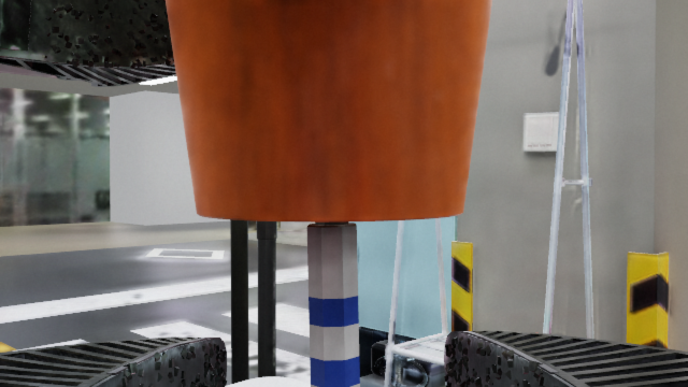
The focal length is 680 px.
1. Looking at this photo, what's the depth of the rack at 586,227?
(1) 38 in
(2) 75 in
2
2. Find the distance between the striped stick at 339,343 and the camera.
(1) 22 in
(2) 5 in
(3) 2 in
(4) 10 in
2
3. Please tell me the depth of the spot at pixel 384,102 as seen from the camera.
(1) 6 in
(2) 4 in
2
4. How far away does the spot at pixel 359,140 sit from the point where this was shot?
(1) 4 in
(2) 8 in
1
